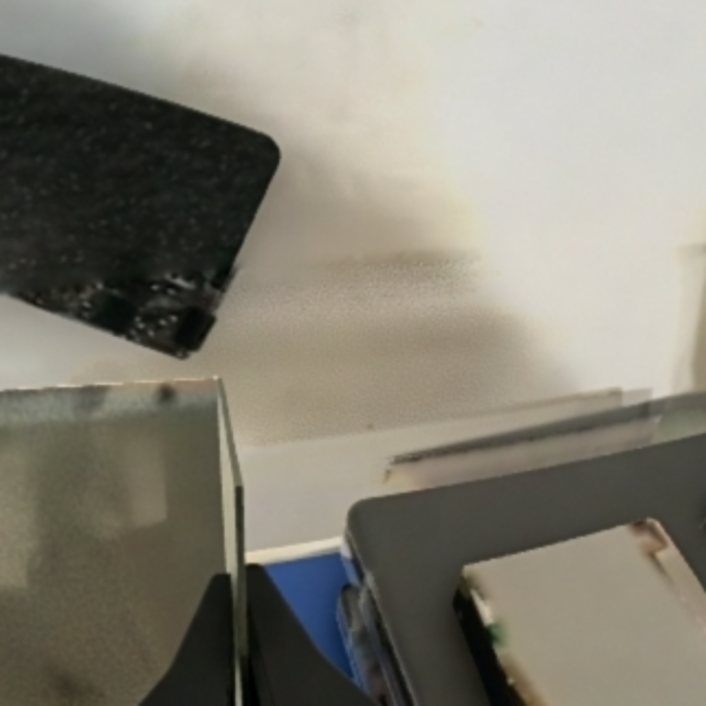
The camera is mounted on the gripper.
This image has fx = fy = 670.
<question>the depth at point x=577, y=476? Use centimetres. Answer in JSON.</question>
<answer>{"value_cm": 33.2}</answer>
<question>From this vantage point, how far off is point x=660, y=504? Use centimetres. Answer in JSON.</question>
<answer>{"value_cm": 31.7}</answer>
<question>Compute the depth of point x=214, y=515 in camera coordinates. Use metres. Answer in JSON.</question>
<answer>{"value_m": 0.149}</answer>
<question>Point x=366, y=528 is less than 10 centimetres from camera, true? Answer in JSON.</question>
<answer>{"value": false}</answer>
